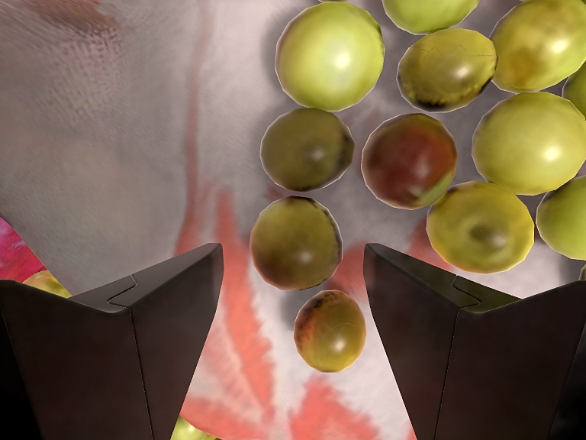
Prompt: From the camera's point of view, is the round fruit at 309,246 more than 6 in away?
A. No B. Yes
Response: A. No

Prompt: From the camera's point of view, is the point at 445,400 more than 5 in away?
A. Yes B. No
Response: B. No

Prompt: From the camera's point of view, is the point at 203,249 more than 9.4 in away?
A. No B. Yes
Response: A. No

Prompt: From the camera's point of view, is the point at 407,366 more than 1.4 in away?
A. No B. Yes
Response: B. Yes

Prompt: From the camera's point of view, is the point at 301,330 more than 3.3 in away?
A. No B. Yes
Response: B. Yes

Prompt: From the camera's point of view, is the point at 427,117 more than 9 in away?
A. Yes B. No
Response: B. No

Prompt: Please report the distance between the lens and the point at 421,114.
A. 2.1 in B. 4.5 in
Response: B. 4.5 in

Prompt: Work out how far the point at 370,250 is from the camera's viewpoint.
A. 2.8 in B. 3.9 in
Response: B. 3.9 in

